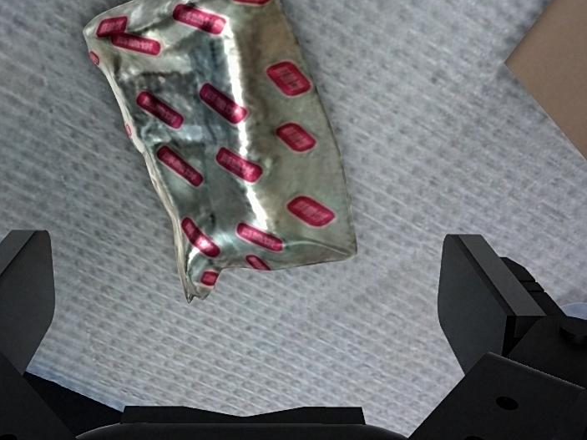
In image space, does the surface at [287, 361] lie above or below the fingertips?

Below.

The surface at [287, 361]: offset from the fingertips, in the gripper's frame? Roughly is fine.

2 cm to the right / 16 cm down / 20 cm forward.

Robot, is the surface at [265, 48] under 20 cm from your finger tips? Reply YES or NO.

YES.

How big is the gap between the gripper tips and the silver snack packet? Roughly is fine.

About 15 cm.

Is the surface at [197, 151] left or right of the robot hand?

Left.

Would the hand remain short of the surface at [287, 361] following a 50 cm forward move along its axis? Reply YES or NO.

NO.

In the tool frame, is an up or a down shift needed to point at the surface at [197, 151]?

Down.

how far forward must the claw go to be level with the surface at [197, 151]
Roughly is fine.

About 15 cm.

